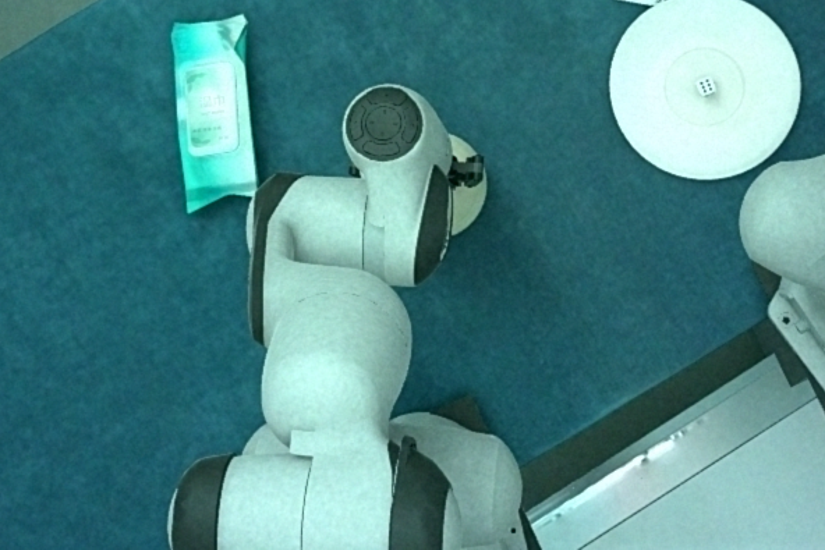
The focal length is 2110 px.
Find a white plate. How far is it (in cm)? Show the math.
Location: (712, 126)
Edges: (610, 86), (799, 86)
Size in the image = 799 - 610 = 189 px
Real size ≈ 20.2 cm
Depth = focal length · real size / size in the image = 2110 · 20.2 / 189 = 225.5 cm
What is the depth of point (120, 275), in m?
2.311
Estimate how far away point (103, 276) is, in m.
2.313
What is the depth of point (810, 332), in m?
2.209
